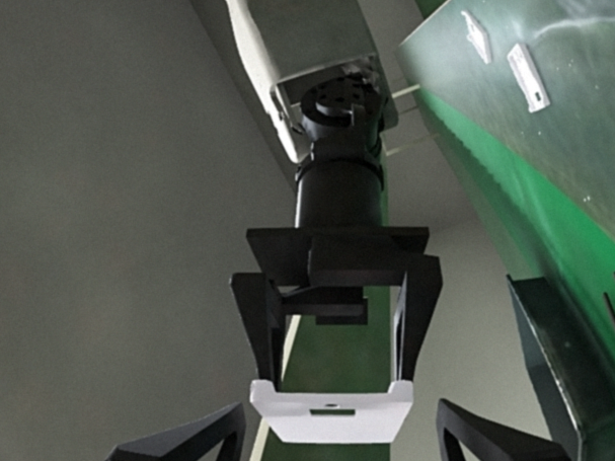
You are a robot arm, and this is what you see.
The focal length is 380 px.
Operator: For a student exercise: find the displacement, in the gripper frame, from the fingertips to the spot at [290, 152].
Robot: Left by 43 millimeters, up by 120 millimeters, forward by 160 millimeters.
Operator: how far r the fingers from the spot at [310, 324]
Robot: 423 millimeters.
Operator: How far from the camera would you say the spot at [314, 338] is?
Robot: 583 millimeters.
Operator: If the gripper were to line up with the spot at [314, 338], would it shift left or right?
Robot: Left.
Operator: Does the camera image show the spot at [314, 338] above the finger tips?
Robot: Yes.
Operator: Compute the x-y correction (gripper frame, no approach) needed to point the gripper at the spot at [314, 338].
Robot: Left by 52 millimeters, down by 147 millimeters.
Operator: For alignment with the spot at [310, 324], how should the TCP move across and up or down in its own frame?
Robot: Left by 59 millimeters, down by 127 millimeters.
